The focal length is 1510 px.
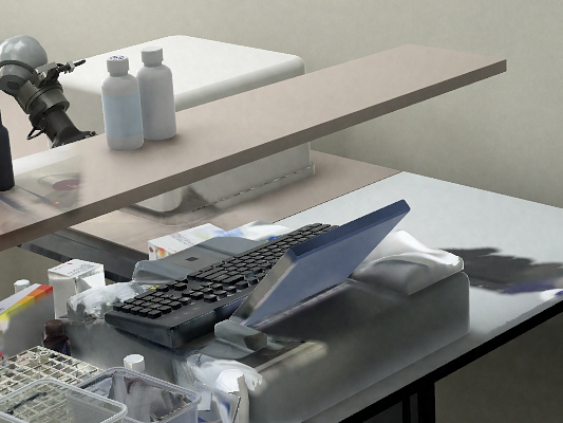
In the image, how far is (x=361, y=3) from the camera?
2950 millimetres

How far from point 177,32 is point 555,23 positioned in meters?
1.019

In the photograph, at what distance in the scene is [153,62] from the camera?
1.854 m

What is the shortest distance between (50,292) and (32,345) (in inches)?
3.24

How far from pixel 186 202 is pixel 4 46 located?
0.439 m

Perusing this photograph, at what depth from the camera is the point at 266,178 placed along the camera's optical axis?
290.9cm

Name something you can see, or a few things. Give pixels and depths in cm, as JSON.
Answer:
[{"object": "small white bottle", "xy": [120, 88], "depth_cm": 181.6}, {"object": "dark bottle", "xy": [0, 135], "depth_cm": 169.8}]

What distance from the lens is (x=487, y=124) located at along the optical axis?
2.810m

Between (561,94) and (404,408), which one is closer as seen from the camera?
(404,408)

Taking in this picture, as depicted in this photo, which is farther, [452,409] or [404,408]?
[452,409]

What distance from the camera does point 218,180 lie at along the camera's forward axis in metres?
2.816

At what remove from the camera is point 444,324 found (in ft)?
7.227

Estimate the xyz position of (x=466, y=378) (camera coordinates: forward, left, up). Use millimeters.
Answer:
(3031, -372, -335)

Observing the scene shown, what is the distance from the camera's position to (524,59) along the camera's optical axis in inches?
106.61

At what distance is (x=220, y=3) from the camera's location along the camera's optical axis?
324.1 centimetres

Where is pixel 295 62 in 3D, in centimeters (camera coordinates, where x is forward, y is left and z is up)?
(291.2, -2.7, 28.7)

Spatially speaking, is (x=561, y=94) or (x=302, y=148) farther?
(x=302, y=148)

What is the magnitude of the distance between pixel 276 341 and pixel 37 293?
0.402m
